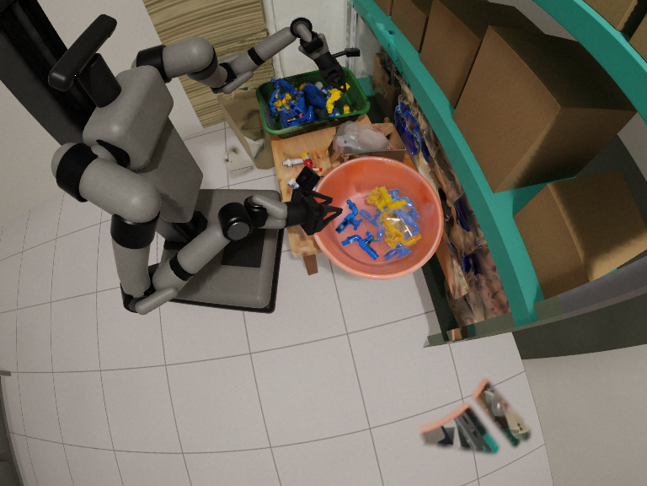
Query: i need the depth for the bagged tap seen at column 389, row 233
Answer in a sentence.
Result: In camera coordinates, the bagged tap seen at column 389, row 233 has a depth of 84.3 centimeters.
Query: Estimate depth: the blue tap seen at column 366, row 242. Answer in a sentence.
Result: The blue tap seen at column 366, row 242 is at a depth of 87.8 centimeters.
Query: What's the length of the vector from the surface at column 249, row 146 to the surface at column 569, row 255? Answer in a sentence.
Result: The distance of the surface at column 249, row 146 from the surface at column 569, row 255 is about 126.0 centimeters.
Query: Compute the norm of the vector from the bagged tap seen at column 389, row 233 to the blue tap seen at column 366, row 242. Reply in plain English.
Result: Straight-line distance, the bagged tap seen at column 389, row 233 to the blue tap seen at column 366, row 242: 7.6 centimeters.
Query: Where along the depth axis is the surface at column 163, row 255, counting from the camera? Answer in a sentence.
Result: The distance from the camera to the surface at column 163, row 255 comes out to 111.3 centimeters.
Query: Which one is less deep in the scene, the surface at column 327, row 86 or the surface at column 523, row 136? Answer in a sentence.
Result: The nearer to the camera, of the surface at column 327, row 86 and the surface at column 523, row 136, is the surface at column 523, row 136.
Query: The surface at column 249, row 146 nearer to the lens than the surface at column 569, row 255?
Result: no
